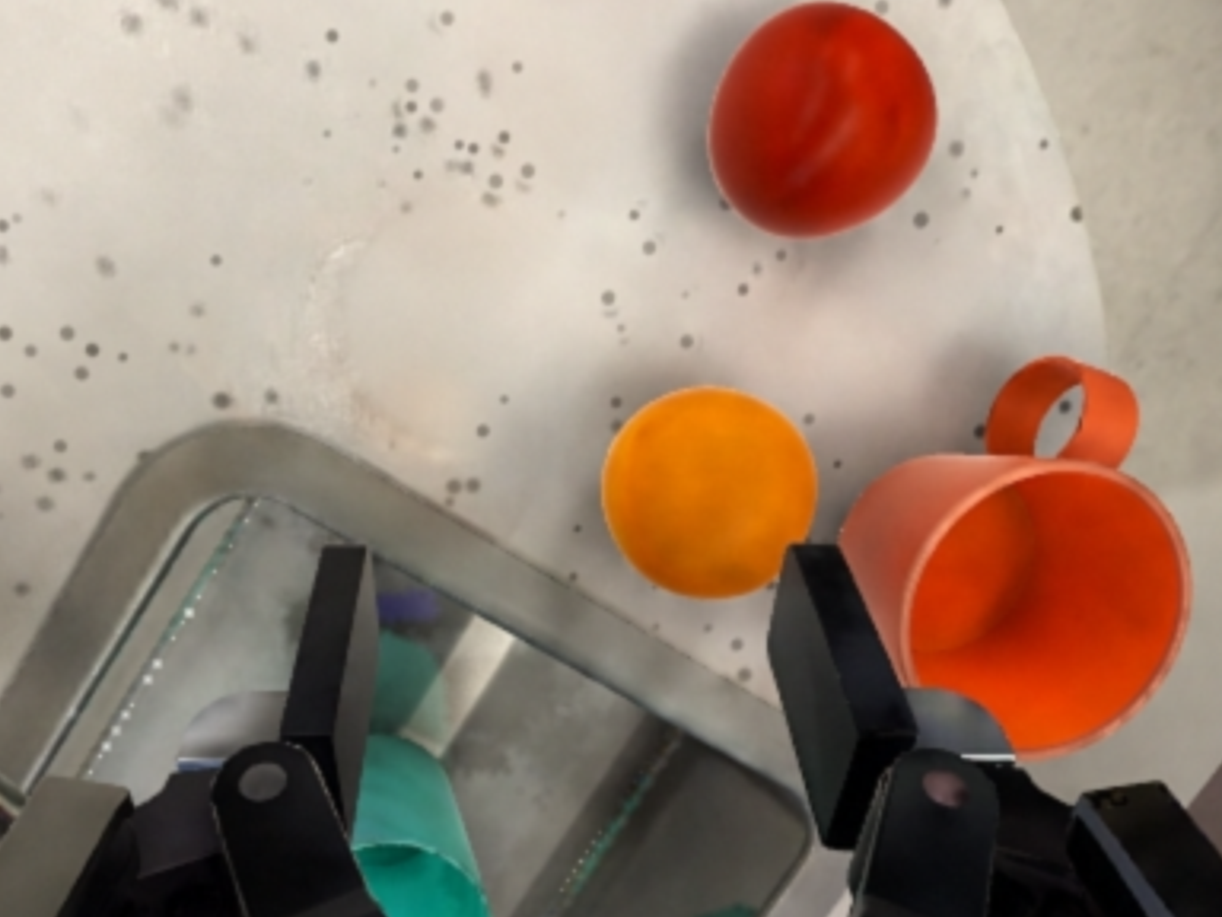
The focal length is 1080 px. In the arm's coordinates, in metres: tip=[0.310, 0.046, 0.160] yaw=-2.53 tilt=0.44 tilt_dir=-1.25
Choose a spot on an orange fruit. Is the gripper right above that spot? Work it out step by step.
Orange fruit: at (688, 533)
Going straight down, the gripper lands at: (515, 488)
Error right in the image ≈ 0.026 m
Error up in the image ≈ -0.001 m
Image right, in the arm's axes = (cos(yaw), sin(yaw)) = (cos(-2.53), sin(-2.53)) = (-0.819, -0.574)
Image up, in the arm's axes = (-sin(yaw), cos(yaw)) = (0.574, -0.819)
Move = error right × image right + error up × image up = 0.026 × (-0.819, -0.574) + (-0.001) × (0.574, -0.819) = (-0.022, -0.014) m
Target = tip + move = (0.310, 0.046) + (-0.022, -0.014) = (0.288, 0.032) m
Length of the move = √((-0.022)² + (-0.014)²) = 0.026 m
Lined up (within 0.02 m)? 0.026 ≥ 0.02, so no
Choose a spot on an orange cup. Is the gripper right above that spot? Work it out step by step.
Orange cup: at (1061, 552)
Going straight down, the gripper lands at: (515, 488)
Error right in the image ≈ 0.117 m
Error up in the image ≈ -0.015 m
Image right, in the arm's axes = (cos(yaw), sin(yaw)) = (cos(-2.53), sin(-2.53)) = (-0.819, -0.574)
Image up, in the arm's axes = (-sin(yaw), cos(yaw)) = (0.574, -0.819)
Move = error right × image right + error up × image up = 0.117 × (-0.819, -0.574) + (-0.015) × (0.574, -0.819) = (-0.104, -0.055) m
Target = tip + move = (0.310, 0.046) + (-0.104, -0.055) = (0.206, -0.009) m
Length of the move = √((-0.104)² + (-0.055)²) = 0.118 m
Lined up (within 0.02 m)? 0.118 ≥ 0.02, so no
